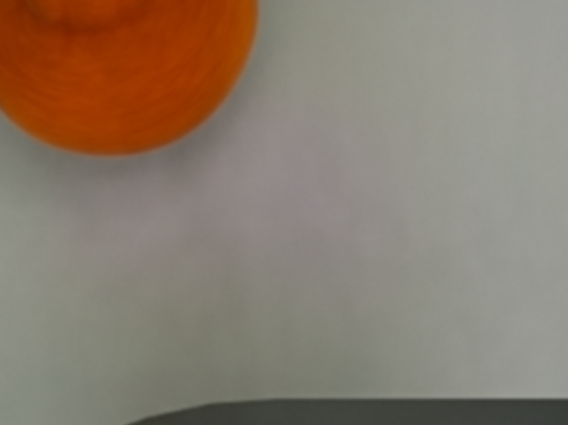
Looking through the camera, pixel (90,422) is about 38.1 centimetres away.
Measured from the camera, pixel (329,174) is 39.4 centimetres away.
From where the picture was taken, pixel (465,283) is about 39.1 centimetres away.
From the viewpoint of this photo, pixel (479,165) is 39.6 centimetres away.
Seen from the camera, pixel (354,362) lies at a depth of 38.6 centimetres.
